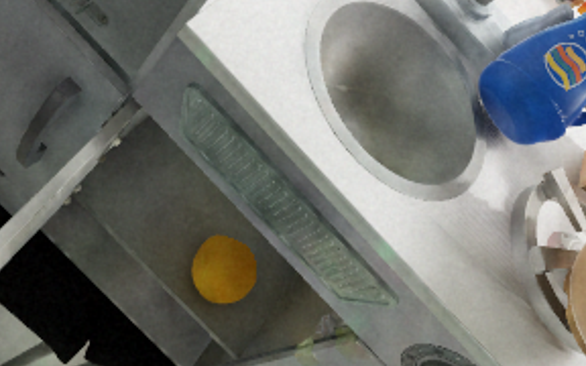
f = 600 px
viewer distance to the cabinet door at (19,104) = 472 millimetres
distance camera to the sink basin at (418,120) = 494 millimetres
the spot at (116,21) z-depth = 420 millimetres
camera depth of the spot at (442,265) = 389 millimetres
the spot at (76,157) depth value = 366 millimetres
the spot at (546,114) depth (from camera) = 448 millimetres
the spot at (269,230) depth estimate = 421 millimetres
